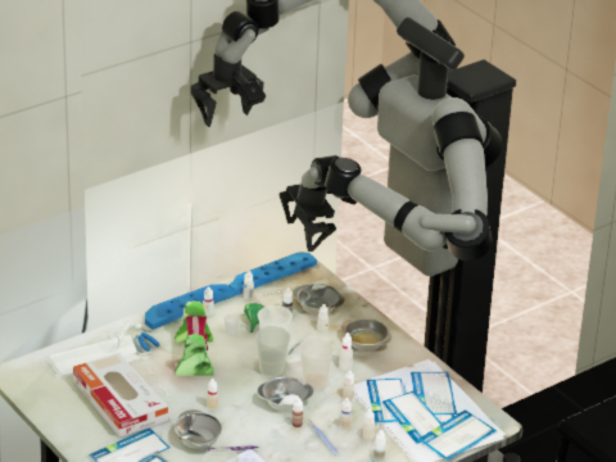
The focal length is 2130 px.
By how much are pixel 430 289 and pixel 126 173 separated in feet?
2.654

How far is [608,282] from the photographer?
5.568 metres

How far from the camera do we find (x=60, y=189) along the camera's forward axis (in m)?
4.209

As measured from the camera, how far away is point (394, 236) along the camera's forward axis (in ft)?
15.182

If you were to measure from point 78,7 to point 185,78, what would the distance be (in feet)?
1.264

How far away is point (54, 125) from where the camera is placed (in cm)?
412.2

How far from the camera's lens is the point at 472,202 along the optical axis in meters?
4.140

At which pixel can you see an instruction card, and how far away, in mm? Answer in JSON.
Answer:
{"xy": [411, 412], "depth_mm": 4225}

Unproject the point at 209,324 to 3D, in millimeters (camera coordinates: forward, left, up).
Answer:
(4459, 205, -194)

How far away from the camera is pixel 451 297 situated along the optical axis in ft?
15.513

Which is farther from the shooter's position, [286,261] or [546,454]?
[546,454]

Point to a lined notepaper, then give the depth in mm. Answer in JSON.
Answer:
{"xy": [419, 451], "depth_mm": 4133}

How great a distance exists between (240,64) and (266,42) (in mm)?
196

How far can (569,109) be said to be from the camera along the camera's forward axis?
6.156m

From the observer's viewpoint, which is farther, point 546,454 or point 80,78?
point 546,454

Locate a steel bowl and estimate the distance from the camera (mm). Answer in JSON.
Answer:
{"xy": [280, 389], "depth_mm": 4271}

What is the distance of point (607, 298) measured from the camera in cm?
559.7

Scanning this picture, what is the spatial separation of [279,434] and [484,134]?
732mm

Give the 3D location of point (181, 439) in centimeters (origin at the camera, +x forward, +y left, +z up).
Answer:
(410.9, 24.3, -40.1)

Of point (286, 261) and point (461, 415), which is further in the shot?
point (286, 261)
